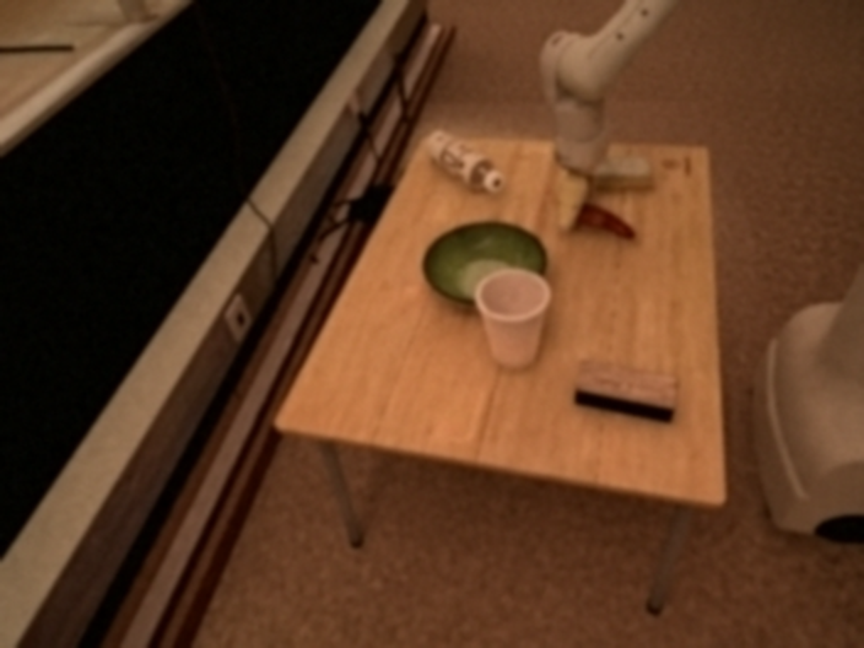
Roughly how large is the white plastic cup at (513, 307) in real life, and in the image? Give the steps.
True size ~ 14.6 cm
Endpoints: (513, 270), (513, 369)
Size in the image = 369 - 270 = 99 px
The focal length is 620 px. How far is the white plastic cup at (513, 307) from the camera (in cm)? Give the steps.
Depth = focal length * true size / size in the image = 620 * 14.6 / 99 = 91.4 cm
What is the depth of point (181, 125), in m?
1.215
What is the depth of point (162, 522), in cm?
124.3
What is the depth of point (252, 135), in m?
1.476
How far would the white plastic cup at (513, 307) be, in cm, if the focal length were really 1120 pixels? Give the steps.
Depth = focal length * true size / size in the image = 1120 * 14.6 / 99 = 165.2 cm
